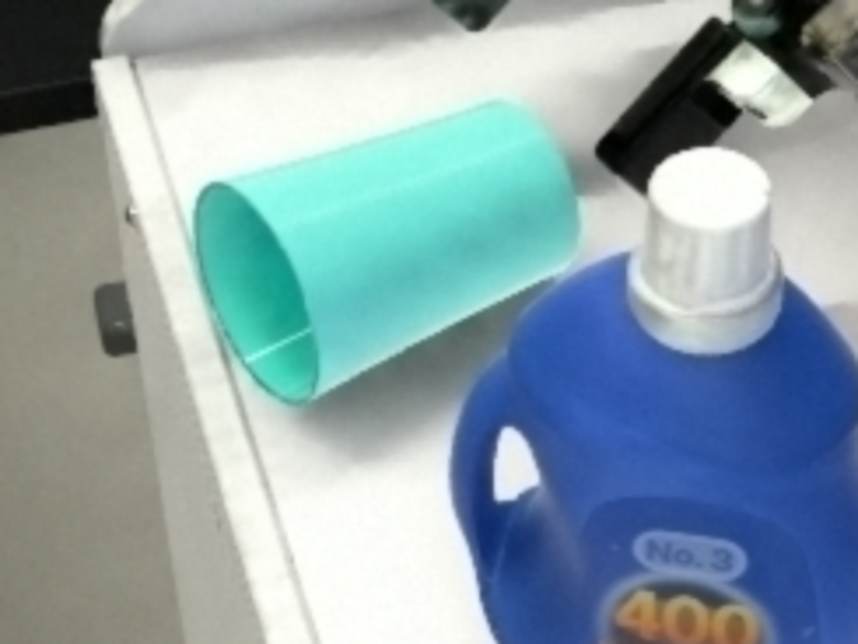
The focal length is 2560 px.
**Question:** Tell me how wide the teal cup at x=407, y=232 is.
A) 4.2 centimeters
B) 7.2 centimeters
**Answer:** A

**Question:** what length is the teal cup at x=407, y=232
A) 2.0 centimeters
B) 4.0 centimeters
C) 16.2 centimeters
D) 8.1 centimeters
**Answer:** D

